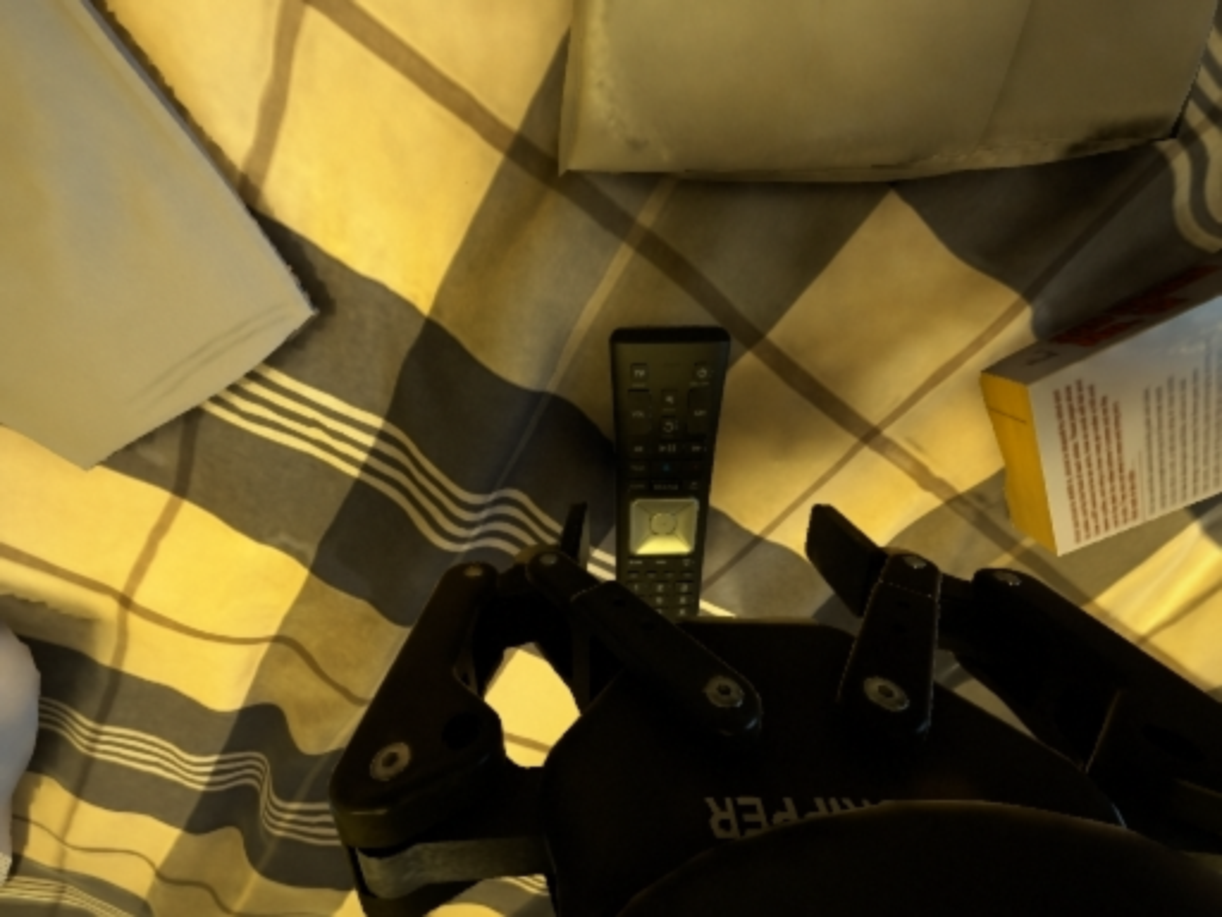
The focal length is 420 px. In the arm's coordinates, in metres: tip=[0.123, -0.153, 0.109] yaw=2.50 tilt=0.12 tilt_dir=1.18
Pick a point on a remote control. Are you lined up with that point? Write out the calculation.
Remote control: at (676, 488)
Spot straight below the gripper: (679, 473)
Error right in the picture ~ -0.001 m
Error up in the picture ~ -0.007 m
Picture right, in the arm's axes = (cos(yaw), sin(yaw)) = (cos(2.50), sin(2.50)) = (-0.801, 0.598)
Picture up, in the arm's axes = (-sin(yaw), cos(yaw)) = (-0.598, -0.801)
Move = error right * picture right + error up * picture up = -0.001 * (-0.801, 0.598) + (-0.007) * (-0.598, -0.801) = (0.005, 0.005) m
Goal = tip + move = (0.123, -0.153) + (0.005, 0.005) = (0.128, -0.148) m
Distance to move = sqrt(0.005**2 + 0.005**2) = 0.007 m
Lined up (within 0.02 m)? 0.007 < 0.02, so yes
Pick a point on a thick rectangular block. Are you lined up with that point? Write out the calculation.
Thick rectangular block: at (1077, 474)
Spot straight below the gripper: (679, 473)
Error right in the picture ~ 0.183 m
Error up in the picture ~ 0.002 m
Picture right, in the arm's axes = (cos(yaw), sin(yaw)) = (cos(2.50), sin(2.50)) = (-0.801, 0.598)
Picture up, in the arm's axes = (-sin(yaw), cos(yaw)) = (-0.598, -0.801)
Move = error right * picture right + error up * picture up = 0.183 * (-0.801, 0.598) + 0.002 * (-0.598, -0.801) = (-0.148, 0.108) m
Goal = tip + move = (0.123, -0.153) + (-0.148, 0.108) = (-0.025, -0.045) m
Distance to move = sqrt((-0.148)**2 + 0.108**2) = 0.183 m
Lined up (within 0.02 m)? 0.183 >= 0.02, so no
